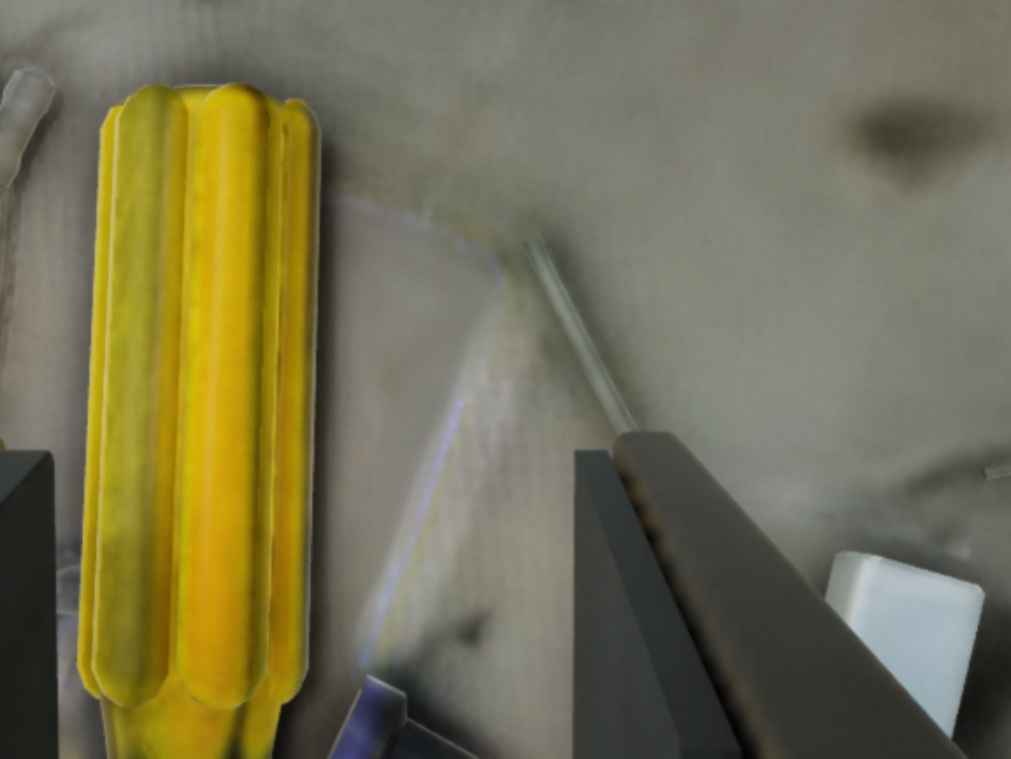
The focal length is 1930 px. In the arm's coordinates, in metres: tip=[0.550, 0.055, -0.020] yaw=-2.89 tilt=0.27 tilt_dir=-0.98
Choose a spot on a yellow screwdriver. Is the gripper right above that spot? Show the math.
Yellow screwdriver: at (209, 612)
Spot straight below the gripper: (390, 639)
Gap right in the image ≈ -0.013 m
Gap up in the image ≈ 0.003 m
Image right, in the arm's axes = (cos(yaw), sin(yaw)) = (cos(-2.89), sin(-2.89)) = (-0.969, -0.249)
Image up, in the arm's axes = (-sin(yaw), cos(yaw)) = (0.249, -0.969)
Move = gap right · image right + gap up · image up = -0.013 · (-0.969, -0.249) + 0.003 · (0.249, -0.969) = (0.013, 0.000) m
New position = tip + move = (0.550, 0.055) + (0.013, 0.000) = (0.563, 0.055) m
Length of the move = √(0.013² + 0.000²) = 0.013 m
Lined up (within 0.02 m)? 0.013 < 0.02, so yes
